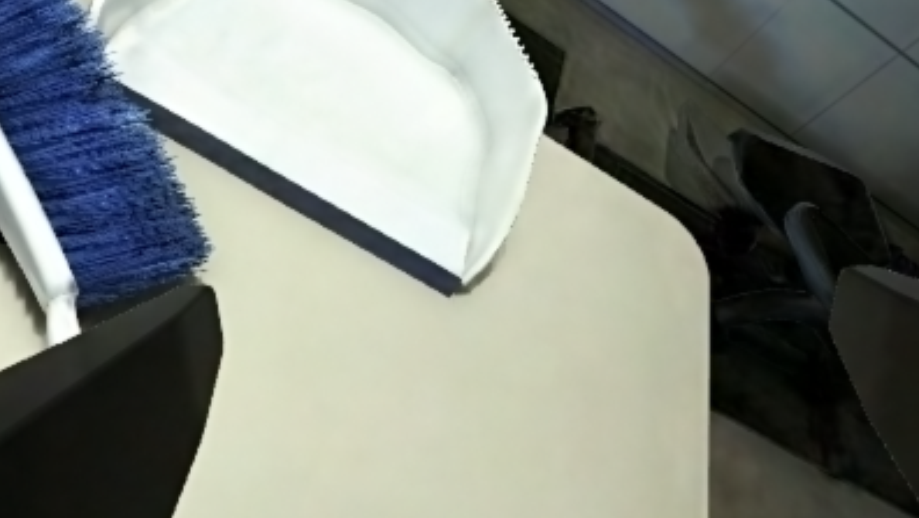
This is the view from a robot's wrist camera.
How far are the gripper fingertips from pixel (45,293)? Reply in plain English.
Pixel (45,293) is located 262 millimeters from the end effector's fingertips.
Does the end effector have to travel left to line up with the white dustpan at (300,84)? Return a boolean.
true
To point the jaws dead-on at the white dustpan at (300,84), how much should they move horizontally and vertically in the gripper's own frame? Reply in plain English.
To center the white dustpan at (300,84) on the tool axis, the gripper moves 98 millimeters to the left and 52 millimeters down.
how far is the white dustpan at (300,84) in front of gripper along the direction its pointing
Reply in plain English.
Measured along the approach axis, the fingertips are short of the white dustpan at (300,84) by 376 millimeters.
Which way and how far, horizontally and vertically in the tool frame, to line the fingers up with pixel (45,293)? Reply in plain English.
To line the gripper up with pixel (45,293) in its own frame, it should move 169 millimeters to the left and 90 millimeters down.
